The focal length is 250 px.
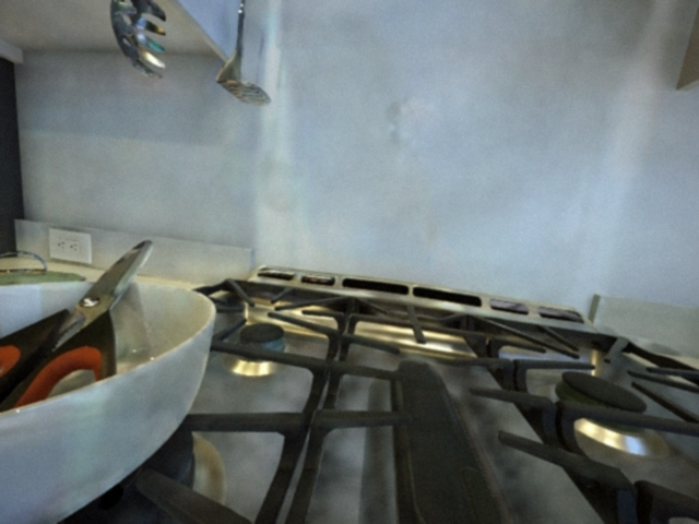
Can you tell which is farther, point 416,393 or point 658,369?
point 658,369

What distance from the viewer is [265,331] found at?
38.6 cm

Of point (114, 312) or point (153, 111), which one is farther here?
point (153, 111)

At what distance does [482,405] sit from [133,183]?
87.6cm

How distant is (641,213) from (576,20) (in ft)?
1.284

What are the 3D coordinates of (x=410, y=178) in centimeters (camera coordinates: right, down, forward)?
(13.2, -18.2, 54.5)

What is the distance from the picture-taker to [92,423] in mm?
96

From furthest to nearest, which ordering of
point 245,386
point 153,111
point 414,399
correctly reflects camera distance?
point 153,111, point 245,386, point 414,399

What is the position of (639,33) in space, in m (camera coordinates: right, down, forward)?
(0.535, -0.422, 0.461)

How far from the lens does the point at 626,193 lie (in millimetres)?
495

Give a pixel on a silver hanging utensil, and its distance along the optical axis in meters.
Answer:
[232,78], 0.459 meters

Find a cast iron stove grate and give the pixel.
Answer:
[692, 374]

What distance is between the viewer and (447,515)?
0.518ft

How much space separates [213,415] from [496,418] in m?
0.324

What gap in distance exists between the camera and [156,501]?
121 millimetres

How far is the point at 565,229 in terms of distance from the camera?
0.517m

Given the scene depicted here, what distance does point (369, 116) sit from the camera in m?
0.540

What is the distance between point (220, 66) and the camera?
1.868ft

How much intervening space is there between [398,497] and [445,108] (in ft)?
2.025
